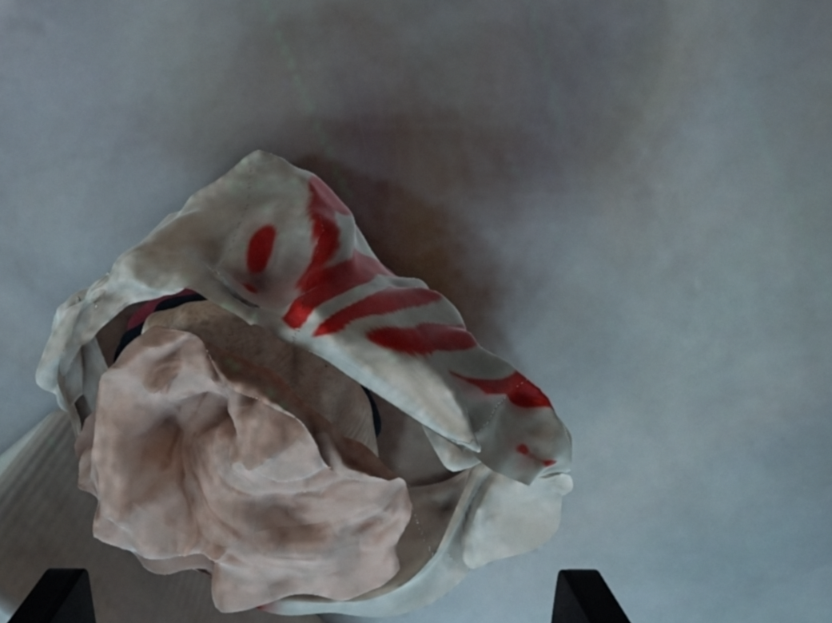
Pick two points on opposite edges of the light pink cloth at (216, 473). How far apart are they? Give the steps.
Real size ≈ 19.0 cm
Endpoints: (96, 404), (394, 575)
Size in the image = √((394 - 96)² + (575 - 404)²) = 344 px
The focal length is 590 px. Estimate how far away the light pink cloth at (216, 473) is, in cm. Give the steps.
Depth = focal length × real size / size in the image = 590 × 19.0 / 344 = 32.6 cm
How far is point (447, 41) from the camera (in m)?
0.36
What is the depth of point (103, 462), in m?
0.31
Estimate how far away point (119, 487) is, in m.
0.31
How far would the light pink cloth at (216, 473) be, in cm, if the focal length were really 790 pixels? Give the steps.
Depth = focal length × real size / size in the image = 790 × 19.0 / 344 = 43.6 cm
